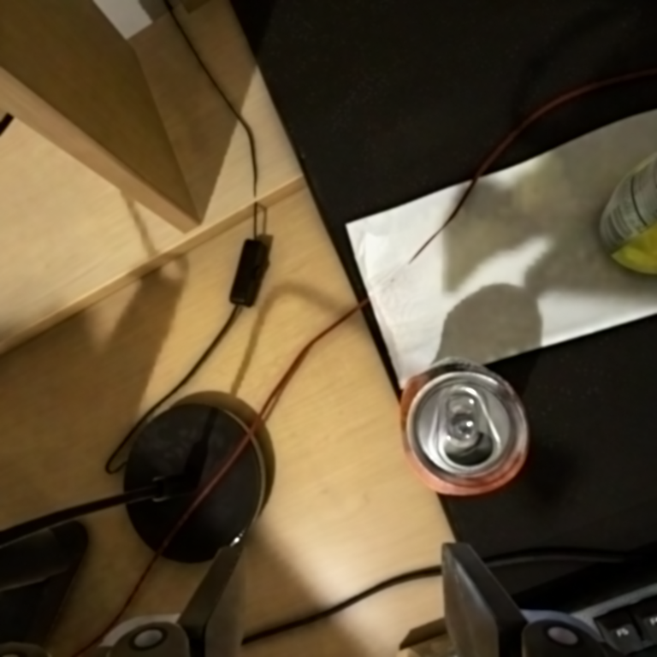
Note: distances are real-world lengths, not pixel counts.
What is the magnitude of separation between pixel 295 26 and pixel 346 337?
0.29 metres

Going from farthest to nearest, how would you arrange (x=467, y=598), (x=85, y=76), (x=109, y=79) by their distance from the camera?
(x=109, y=79) → (x=85, y=76) → (x=467, y=598)

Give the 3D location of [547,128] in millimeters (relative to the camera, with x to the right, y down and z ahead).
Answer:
(173, -158, 326)

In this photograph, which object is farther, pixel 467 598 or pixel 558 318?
pixel 558 318

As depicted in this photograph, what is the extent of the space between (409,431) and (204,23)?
0.44 metres

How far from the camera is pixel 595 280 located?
298mm

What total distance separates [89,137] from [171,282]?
6.16 inches

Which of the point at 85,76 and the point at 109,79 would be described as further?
the point at 109,79

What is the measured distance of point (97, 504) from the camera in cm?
23.4

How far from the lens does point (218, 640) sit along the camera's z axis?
8.0 cm

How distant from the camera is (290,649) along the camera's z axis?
309mm

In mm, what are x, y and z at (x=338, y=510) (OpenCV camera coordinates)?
(8, 140, 318)

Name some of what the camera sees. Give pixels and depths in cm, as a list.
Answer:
- orange soda can [465,440]: 19.6 cm
- black lamp cord [205,354]: 35.8 cm
- black cable [310,619]: 30.4 cm
- red cable [133,594]: 32.3 cm
- lamp cord switch [243,298]: 34.6 cm

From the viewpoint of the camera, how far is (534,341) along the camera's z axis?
0.963 ft

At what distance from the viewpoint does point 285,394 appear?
344mm

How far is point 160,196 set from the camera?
317 millimetres

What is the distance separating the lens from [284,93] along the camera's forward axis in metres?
0.36

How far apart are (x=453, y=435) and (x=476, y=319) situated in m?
0.14
